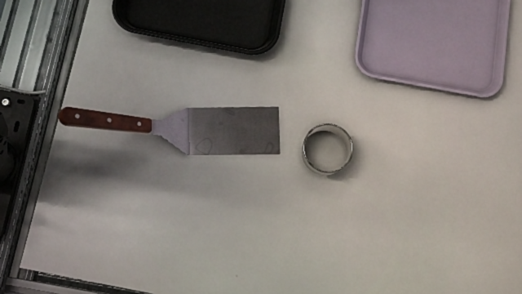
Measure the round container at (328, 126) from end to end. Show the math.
Physical size ~ 7.2 cm
Edges: (301, 149), (353, 149)
Apparent size = 353 - 301 = 52 px
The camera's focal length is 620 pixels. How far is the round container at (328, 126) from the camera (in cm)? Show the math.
Depth = focal length * physical size / apparent size = 620 * 7.2 / 52 = 85.8 cm
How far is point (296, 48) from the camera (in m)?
0.912
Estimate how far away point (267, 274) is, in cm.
84.8
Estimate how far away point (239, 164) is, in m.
0.874
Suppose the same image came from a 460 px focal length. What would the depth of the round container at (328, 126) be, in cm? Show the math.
Depth = focal length * physical size / apparent size = 460 * 7.2 / 52 = 63.7 cm
